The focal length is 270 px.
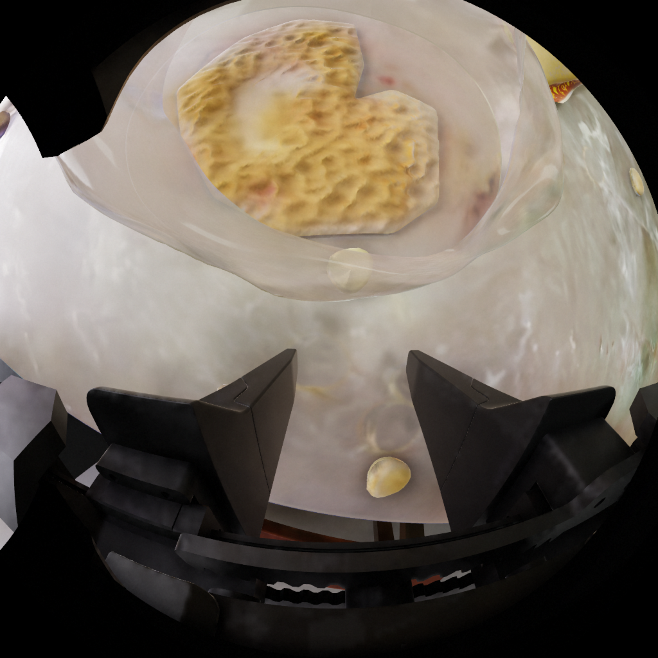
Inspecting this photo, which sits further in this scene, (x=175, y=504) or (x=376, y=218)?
(x=376, y=218)

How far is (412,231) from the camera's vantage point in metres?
0.13

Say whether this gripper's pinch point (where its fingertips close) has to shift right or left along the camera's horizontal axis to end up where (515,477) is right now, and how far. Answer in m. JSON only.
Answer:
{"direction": "right", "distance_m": 0.032}

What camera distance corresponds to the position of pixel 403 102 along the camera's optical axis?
0.12 metres

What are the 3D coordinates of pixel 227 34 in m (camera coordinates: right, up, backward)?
(-0.078, 0.228, -0.112)

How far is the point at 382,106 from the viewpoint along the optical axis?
0.12 m

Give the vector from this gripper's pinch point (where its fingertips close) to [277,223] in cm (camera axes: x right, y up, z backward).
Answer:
(-3.5, 6.5, -1.3)

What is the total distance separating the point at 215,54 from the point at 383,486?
1.016 feet

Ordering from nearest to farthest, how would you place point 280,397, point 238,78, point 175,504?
point 175,504 < point 280,397 < point 238,78

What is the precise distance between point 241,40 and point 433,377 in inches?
9.55

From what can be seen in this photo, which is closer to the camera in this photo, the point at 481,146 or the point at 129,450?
the point at 129,450

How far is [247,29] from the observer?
112 mm

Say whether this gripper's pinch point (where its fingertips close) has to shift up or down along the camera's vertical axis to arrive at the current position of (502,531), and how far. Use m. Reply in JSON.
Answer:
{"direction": "down", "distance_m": 0.016}

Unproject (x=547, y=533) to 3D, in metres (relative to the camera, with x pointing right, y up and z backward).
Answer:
(0.036, -0.033, -0.026)

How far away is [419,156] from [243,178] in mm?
93

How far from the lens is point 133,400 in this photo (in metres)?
0.04

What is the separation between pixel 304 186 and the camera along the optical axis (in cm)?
12.1

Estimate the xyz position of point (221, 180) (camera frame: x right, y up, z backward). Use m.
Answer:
(-0.057, 0.078, -0.123)

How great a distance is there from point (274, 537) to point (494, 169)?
1.752 ft

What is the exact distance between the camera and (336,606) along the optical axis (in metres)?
0.04

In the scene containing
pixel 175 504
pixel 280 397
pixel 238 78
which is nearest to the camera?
pixel 175 504

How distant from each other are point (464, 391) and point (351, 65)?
0.18 m

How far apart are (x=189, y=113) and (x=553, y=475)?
0.725 feet

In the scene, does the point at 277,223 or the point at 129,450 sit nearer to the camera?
the point at 129,450

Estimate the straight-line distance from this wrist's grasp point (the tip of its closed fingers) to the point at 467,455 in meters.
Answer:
0.06

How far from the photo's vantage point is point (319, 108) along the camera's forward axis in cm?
11.6

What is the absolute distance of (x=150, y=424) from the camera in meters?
0.04
